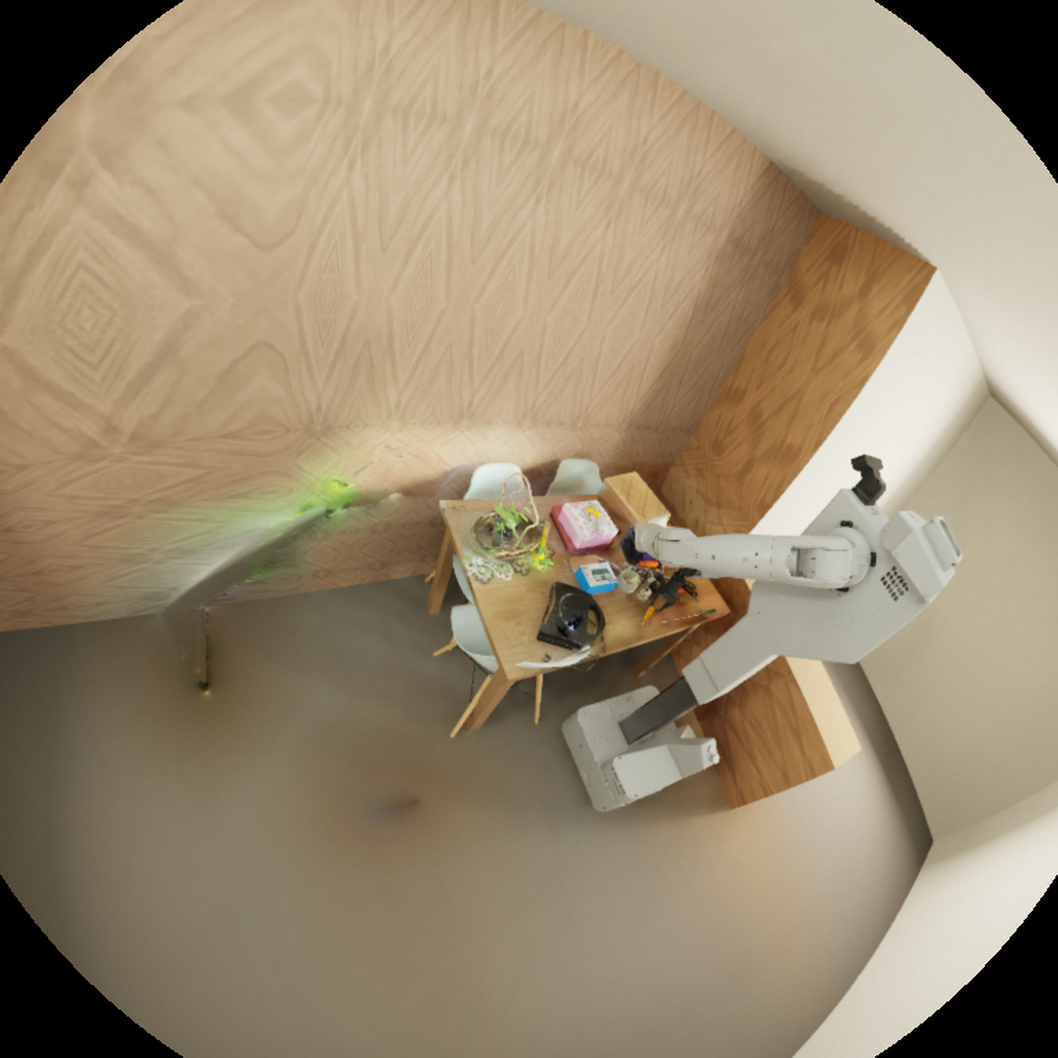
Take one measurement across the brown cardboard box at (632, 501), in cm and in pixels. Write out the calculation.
Physical size ≈ 23.2 cm
Endpoints: (611, 517), (650, 489)
Size in pixels = sqrt((650 - 611)^2 + (517 - 489)^2) = 48 px
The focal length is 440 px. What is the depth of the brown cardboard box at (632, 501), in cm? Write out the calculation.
Depth = focal length * physical size / size in pixels = 440 * 23.2 / 48 = 212.7 cm
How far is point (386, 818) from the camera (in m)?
1.458
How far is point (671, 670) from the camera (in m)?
2.476
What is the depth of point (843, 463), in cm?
185.7
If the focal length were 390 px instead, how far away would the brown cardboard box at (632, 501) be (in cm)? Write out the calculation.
Depth = focal length * physical size / size in pixels = 390 * 23.2 / 48 = 188.5 cm
